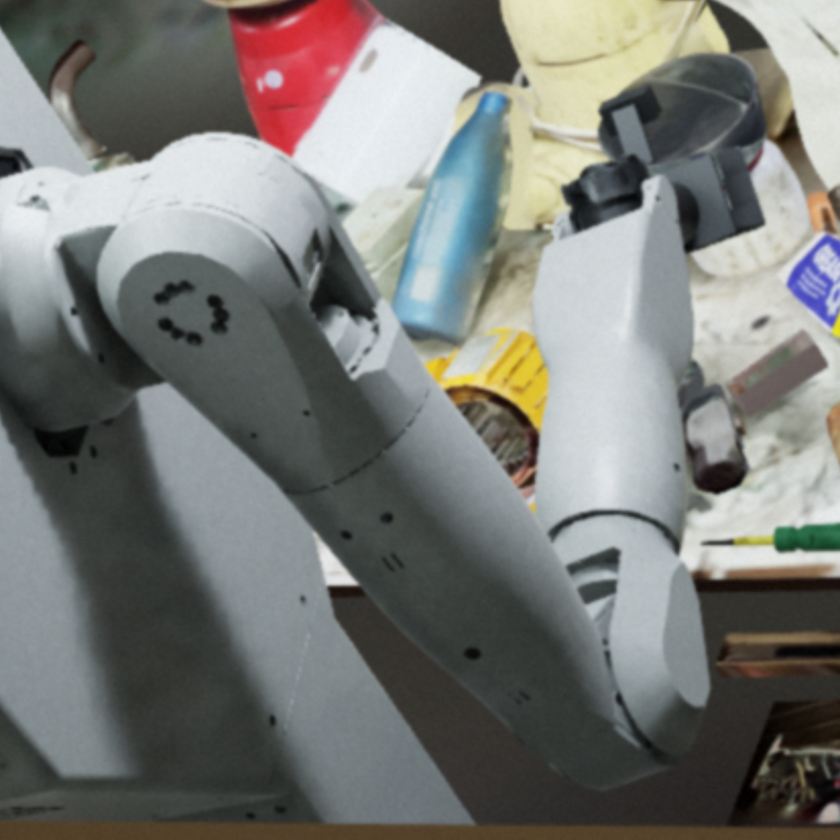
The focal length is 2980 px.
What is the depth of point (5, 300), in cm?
169.8
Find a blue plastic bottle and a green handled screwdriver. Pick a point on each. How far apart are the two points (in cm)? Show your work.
Blue plastic bottle: pixel (485, 171), depth ≈ 288.3 cm
Green handled screwdriver: pixel (808, 542), depth ≈ 246.0 cm
Difference across the image ≈ 43.0 cm
Depth difference = 288.3 - 246.0 = 42.3 cm
Distance = sqrt(difference across the image^2 + depth difference^2) = sqrt(43.0^2 + 42.3^2) = 60.3 cm
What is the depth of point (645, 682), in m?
1.90
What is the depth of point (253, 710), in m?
1.91
